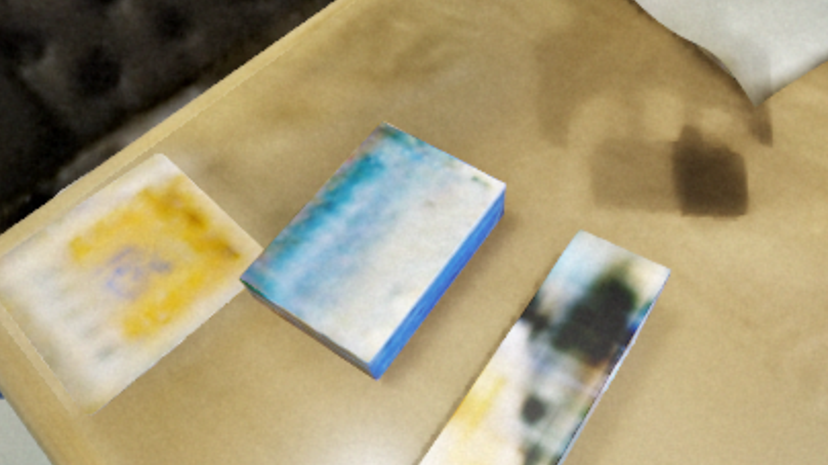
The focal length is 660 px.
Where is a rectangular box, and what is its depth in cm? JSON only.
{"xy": [531, 418], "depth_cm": 24.5}
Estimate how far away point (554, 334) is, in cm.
26.1
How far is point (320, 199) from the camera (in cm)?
31.2
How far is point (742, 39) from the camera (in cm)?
38.0
